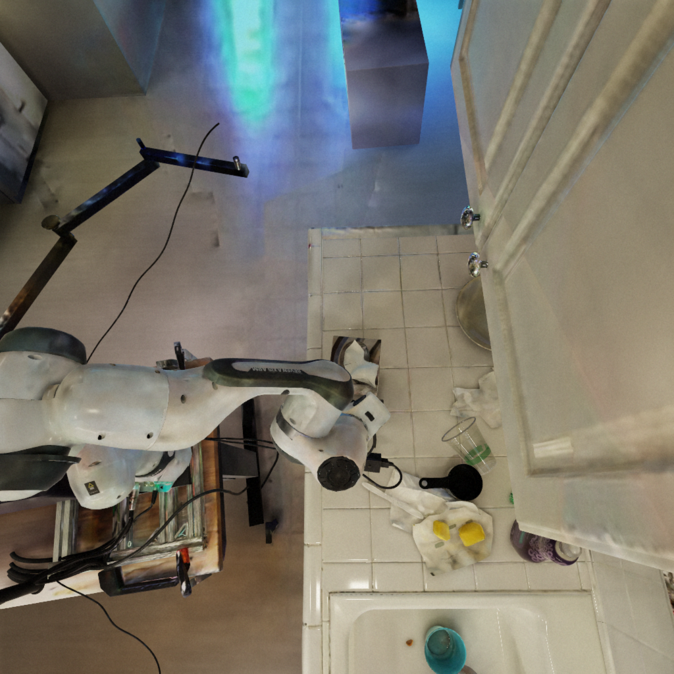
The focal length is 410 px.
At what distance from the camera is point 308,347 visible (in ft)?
3.56

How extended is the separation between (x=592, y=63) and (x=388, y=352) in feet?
2.63

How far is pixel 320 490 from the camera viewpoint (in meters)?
0.96

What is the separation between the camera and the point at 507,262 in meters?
0.50

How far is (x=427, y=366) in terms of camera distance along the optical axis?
1.05 metres

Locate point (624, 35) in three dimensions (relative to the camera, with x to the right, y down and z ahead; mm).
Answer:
(191, -200, 269)

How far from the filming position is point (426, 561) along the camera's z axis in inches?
35.19

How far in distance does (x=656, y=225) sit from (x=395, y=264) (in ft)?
3.01

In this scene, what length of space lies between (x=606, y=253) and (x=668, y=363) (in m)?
0.10

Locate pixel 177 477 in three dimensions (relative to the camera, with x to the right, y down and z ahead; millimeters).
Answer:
(-433, 382, 1100)

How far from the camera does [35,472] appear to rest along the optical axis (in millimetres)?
470

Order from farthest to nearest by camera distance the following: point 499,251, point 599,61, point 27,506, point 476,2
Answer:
point 27,506 > point 476,2 > point 499,251 > point 599,61

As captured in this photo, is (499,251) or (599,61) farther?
(499,251)

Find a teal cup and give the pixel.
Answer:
[443, 655]

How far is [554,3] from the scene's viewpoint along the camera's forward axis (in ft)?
1.21

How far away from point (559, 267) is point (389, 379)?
27.74 inches

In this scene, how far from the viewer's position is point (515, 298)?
0.47 metres

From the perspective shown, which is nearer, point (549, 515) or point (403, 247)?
point (549, 515)

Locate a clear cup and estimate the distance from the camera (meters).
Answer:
[478,455], 0.906 meters

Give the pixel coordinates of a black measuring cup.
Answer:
(465, 489)
